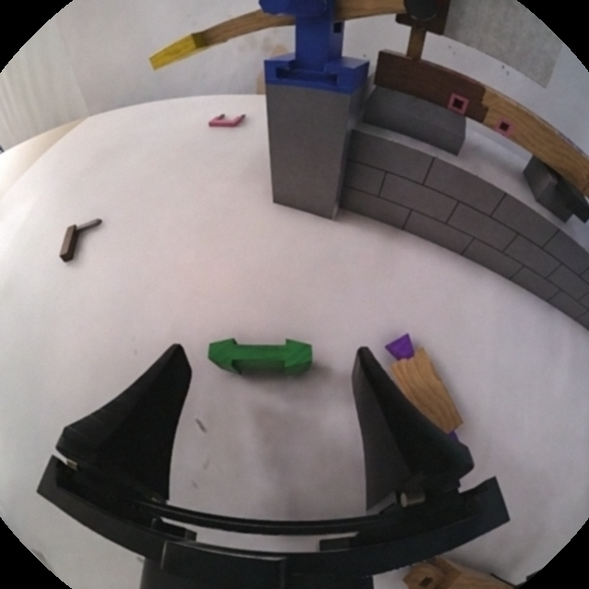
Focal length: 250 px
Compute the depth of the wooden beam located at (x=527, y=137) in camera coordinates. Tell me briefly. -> The camera is 3.7 in from the wooden beam located at (x=527, y=137).
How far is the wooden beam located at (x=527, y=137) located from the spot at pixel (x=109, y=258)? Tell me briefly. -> That's roughly 13.5 in.
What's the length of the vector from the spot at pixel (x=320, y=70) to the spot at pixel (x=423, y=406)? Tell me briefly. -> approx 8.0 in
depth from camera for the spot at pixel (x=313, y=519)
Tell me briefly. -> Its depth is about 4.0 in.
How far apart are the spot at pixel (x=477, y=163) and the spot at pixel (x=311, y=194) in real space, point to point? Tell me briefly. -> Somewhere around 5.2 in.
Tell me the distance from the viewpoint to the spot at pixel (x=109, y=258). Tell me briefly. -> 7.3 in.
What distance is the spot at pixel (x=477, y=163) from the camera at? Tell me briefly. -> Estimated at 5.3 in.
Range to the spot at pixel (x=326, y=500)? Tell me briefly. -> The spot at pixel (x=326, y=500) sits about 4.2 in away.
